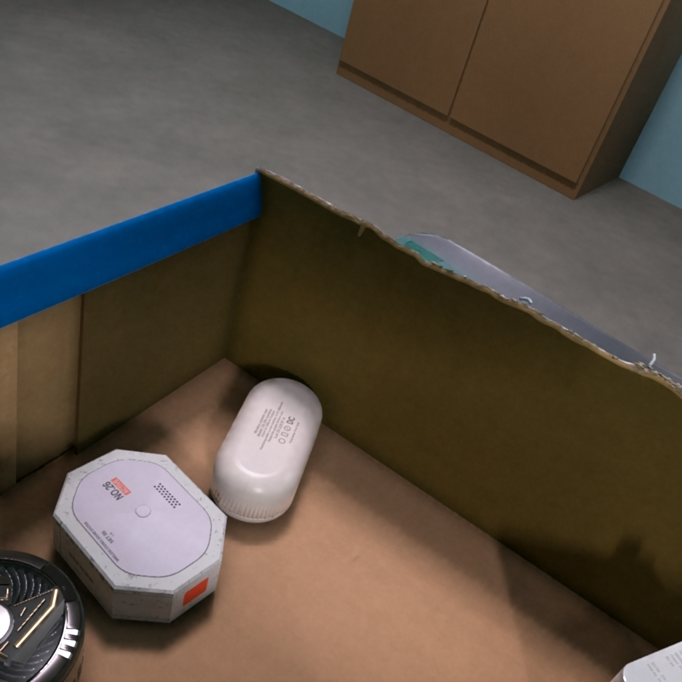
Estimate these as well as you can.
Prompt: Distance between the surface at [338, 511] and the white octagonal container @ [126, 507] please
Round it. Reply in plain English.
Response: The segment joining the surface at [338, 511] and the white octagonal container @ [126, 507] has a length of 4in.

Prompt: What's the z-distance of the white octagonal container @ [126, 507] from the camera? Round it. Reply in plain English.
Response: The white octagonal container @ [126, 507] appears at a camera distance of 11in.

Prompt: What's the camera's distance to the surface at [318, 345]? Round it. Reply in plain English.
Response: Relative to the camera, the surface at [318, 345] sits at a depth of 14in.

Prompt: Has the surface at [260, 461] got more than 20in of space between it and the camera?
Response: no

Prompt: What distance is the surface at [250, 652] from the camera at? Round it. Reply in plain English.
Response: The range from the camera to the surface at [250, 652] is 11in.

